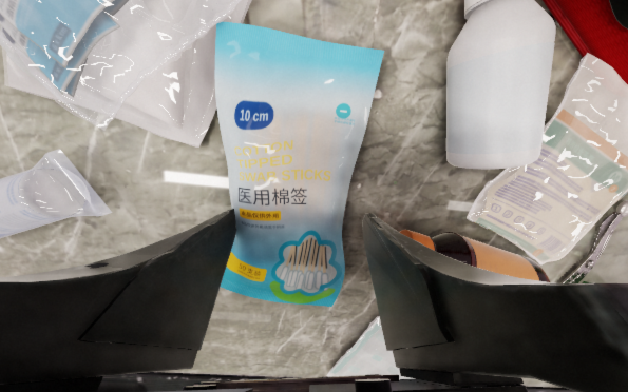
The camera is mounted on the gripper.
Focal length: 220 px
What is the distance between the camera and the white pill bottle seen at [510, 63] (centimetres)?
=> 9.3 cm or so.
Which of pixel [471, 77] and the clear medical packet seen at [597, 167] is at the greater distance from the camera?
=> The clear medical packet seen at [597, 167], by depth.
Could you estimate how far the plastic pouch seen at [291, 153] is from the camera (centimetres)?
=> Around 12.5 cm.
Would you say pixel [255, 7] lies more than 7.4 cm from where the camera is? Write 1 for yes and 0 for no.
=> 1
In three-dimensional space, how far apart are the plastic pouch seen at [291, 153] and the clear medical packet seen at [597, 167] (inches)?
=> They're about 7.9 in apart.
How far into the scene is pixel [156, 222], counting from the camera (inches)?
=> I'd estimate 6.4 in.
